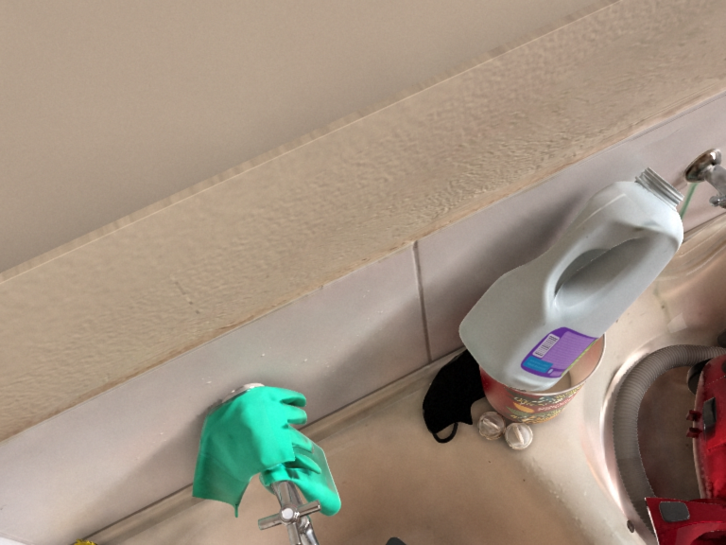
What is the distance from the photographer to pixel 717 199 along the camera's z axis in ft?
2.79

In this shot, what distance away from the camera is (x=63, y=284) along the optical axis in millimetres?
580

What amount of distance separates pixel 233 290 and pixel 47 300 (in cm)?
16.8

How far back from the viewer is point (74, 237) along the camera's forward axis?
560 mm

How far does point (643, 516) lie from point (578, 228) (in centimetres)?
54.0

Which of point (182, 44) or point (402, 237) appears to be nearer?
point (182, 44)

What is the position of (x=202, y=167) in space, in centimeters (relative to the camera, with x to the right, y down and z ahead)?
(-12.5, -8.2, 56.2)

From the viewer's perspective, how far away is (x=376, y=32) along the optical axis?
1.755ft

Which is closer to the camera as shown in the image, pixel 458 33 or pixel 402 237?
pixel 458 33

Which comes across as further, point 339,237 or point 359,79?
point 339,237

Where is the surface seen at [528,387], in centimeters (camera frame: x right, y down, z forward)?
(19.5, 13.5, 84.6)

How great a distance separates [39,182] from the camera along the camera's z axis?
0.50 metres

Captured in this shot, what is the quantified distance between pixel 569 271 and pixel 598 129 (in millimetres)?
153

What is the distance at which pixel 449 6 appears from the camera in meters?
0.55

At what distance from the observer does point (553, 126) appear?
0.72m

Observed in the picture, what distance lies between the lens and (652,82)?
73.4 centimetres

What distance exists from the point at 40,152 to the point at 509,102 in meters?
0.40

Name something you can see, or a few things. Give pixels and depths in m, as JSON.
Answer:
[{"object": "clear cap", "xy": [520, 434], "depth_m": 0.975}, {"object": "black cloth", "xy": [442, 406], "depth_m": 1.023}, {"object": "grey vacuum hose", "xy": [622, 450], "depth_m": 1.093}, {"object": "plastic jug", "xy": [531, 330], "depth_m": 0.793}, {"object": "chrome tap", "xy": [708, 159], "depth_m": 0.902}, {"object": "green rubber glove", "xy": [248, 450], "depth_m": 0.803}]
